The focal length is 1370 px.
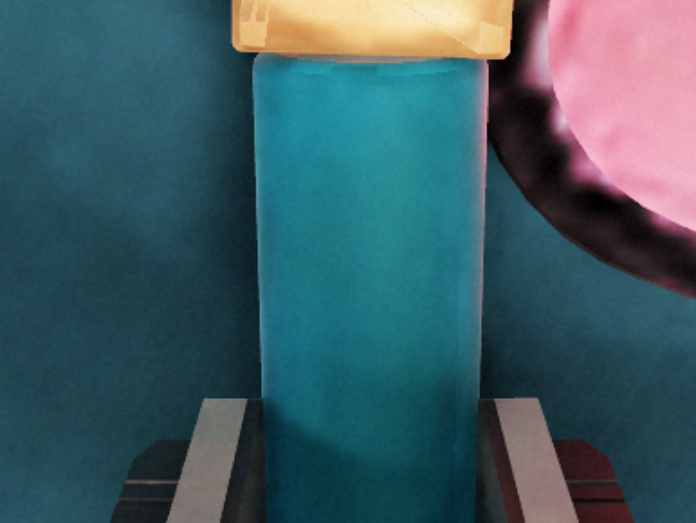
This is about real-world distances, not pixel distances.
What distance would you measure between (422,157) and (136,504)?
0.152ft

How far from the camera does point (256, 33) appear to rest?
0.141 meters

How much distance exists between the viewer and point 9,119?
0.167 m

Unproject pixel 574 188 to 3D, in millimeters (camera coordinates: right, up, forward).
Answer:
(27, 9, 165)

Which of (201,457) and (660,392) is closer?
(201,457)

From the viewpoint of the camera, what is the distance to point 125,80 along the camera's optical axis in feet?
0.542

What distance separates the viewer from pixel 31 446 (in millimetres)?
181

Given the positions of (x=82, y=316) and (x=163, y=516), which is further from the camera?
(x=82, y=316)

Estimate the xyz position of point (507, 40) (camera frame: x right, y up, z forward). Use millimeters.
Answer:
(16, 23, 143)

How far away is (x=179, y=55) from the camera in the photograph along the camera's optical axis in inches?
6.46

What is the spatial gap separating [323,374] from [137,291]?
0.116 ft

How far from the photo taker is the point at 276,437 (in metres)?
0.156

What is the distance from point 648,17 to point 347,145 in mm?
42

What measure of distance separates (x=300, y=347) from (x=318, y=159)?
21mm

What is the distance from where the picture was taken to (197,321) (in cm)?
17.5

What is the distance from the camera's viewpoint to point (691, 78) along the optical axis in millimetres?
161

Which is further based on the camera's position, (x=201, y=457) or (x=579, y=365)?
(x=579, y=365)

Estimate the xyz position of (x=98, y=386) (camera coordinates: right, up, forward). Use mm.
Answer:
(-32, -16, 178)

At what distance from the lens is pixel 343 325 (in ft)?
0.480

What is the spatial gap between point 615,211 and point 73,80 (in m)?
0.067

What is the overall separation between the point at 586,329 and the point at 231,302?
1.78 inches
